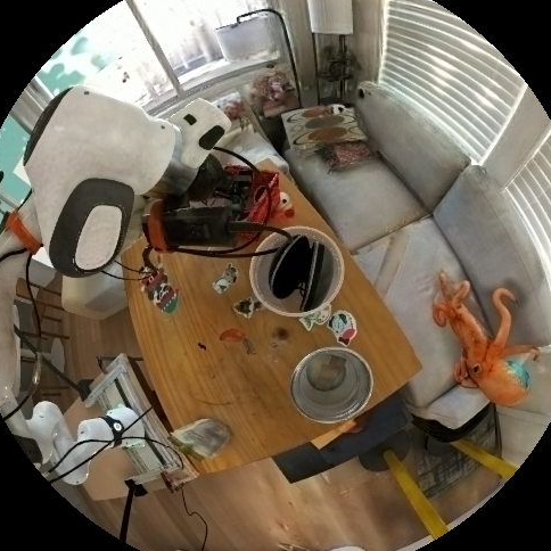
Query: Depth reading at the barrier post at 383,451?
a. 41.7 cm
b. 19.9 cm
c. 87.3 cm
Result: c
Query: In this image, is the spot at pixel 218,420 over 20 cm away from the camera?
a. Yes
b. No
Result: a
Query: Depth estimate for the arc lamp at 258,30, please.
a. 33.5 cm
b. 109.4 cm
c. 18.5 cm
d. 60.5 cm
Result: d
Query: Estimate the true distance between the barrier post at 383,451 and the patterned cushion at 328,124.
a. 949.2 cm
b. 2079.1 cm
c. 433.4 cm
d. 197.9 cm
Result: d
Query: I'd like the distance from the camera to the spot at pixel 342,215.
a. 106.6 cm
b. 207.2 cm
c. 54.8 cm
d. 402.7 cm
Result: a
